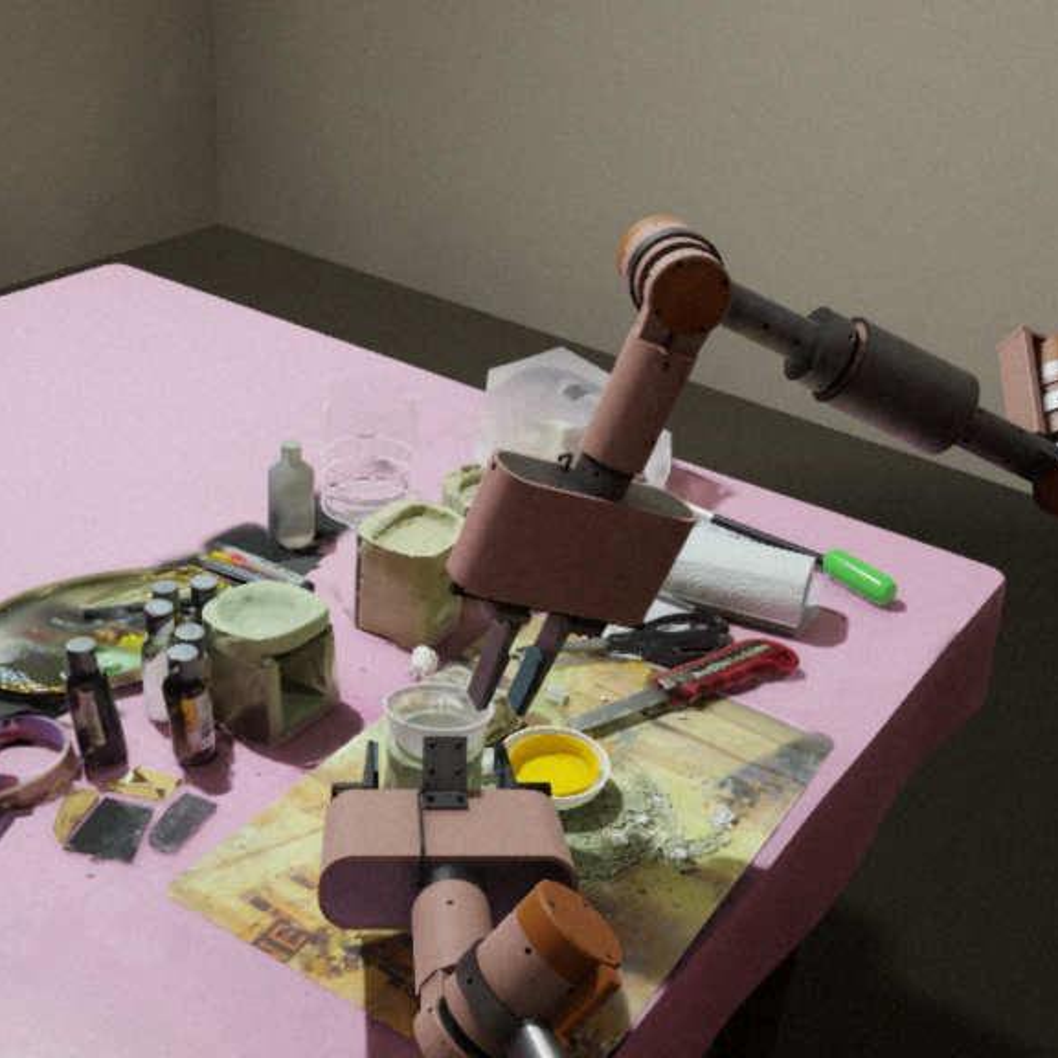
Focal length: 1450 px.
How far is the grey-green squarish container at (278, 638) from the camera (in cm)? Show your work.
Physical size: about 12.4 cm
Edge pixels: (261, 582), (281, 741)
Size in the image = sqrt((281 - 261)^2 + (741 - 582)^2) = 160 px
Distance from the camera = focal length * physical size / size in the image = 1450 * 12.4 / 160 = 112.4 cm
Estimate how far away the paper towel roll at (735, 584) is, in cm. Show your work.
Physical size: about 6.4 cm
Edge pixels: (729, 611), (747, 540)
Size in the image = sqrt((747 - 729)^2 + (611 - 540)^2) = 73 px
Distance from the camera = focal length * physical size / size in the image = 1450 * 6.4 / 73 = 127.1 cm
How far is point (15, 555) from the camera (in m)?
1.28
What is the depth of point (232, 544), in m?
1.32
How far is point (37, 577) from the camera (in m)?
1.25
